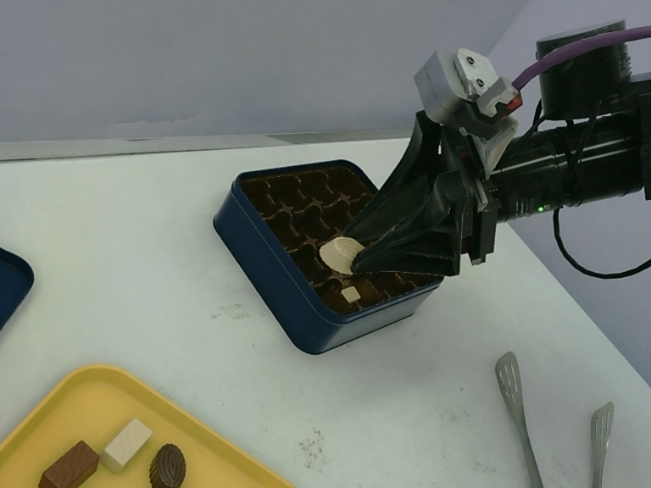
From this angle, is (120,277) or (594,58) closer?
(594,58)

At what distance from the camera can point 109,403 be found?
50.0cm

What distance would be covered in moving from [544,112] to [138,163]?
41.2cm

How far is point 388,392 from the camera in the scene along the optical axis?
2.125 feet

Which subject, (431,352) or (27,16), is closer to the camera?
(27,16)

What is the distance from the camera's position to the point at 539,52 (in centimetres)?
45.0

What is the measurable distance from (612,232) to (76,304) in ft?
2.350

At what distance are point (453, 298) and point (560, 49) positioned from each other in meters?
0.478

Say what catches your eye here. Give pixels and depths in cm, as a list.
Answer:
- dark blue box (279, 295): 63.2 cm
- dark oval chocolate (169, 463): 47.0 cm
- brown rectangular chocolate (64, 467): 43.7 cm
- white chocolate (338, 254): 51.0 cm

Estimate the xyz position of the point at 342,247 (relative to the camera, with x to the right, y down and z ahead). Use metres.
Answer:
(0.012, 0.003, 0.509)

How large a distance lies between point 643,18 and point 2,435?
85.7 cm

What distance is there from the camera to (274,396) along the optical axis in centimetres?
58.1

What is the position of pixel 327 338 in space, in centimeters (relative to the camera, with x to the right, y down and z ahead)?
(0.2, 8.6, 61.7)

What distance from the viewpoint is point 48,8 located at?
566 mm

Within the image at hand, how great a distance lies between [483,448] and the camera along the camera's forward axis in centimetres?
65.9

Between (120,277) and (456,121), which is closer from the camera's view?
(456,121)

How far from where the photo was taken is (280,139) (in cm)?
88.1

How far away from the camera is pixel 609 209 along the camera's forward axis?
93.4cm
